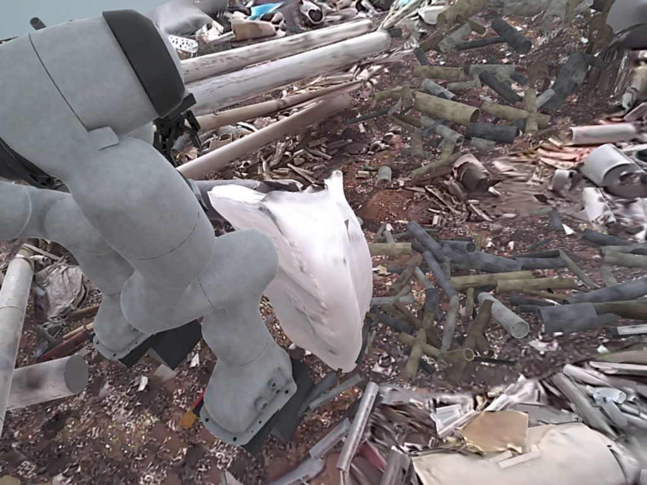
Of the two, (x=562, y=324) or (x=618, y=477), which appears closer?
(x=618, y=477)

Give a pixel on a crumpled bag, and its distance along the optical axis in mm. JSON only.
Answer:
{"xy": [71, 299], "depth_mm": 1331}

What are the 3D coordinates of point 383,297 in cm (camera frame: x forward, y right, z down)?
(110.3, 17.9, 16.2)

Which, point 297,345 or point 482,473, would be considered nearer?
point 482,473

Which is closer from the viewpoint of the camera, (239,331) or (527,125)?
(239,331)

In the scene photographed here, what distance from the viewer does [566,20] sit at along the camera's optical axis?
1.765 m

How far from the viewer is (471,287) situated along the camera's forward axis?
3.485 feet

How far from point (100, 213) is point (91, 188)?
24 millimetres

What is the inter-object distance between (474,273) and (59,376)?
3.991 ft

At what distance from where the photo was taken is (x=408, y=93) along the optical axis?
1.653 metres

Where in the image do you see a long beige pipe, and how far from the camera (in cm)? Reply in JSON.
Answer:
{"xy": [243, 148], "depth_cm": 151.3}

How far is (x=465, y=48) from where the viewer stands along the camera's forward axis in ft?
6.306

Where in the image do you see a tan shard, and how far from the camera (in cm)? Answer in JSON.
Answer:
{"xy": [511, 431], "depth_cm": 72.1}

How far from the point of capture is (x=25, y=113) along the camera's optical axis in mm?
318

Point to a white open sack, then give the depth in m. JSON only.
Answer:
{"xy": [308, 274], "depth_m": 0.741}

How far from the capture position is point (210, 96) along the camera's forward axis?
4.382 feet

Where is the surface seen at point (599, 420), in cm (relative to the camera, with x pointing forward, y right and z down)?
(70.4, 52.2, 33.7)

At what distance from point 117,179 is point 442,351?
81.5 centimetres

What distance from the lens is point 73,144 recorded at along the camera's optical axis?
34.6cm

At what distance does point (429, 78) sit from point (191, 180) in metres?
1.496

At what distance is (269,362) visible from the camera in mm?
746
